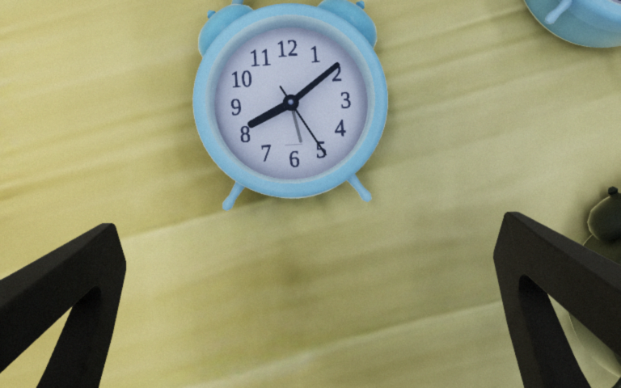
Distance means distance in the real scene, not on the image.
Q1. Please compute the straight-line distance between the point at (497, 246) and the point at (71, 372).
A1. 9.6cm

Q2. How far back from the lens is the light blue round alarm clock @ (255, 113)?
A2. 22.2cm

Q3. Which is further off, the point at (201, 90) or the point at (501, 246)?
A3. The point at (201, 90)

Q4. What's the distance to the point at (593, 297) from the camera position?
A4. 8.1cm

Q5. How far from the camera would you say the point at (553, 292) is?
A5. 9.3cm

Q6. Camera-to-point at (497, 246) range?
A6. 11.9cm

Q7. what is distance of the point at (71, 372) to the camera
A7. 10.1cm

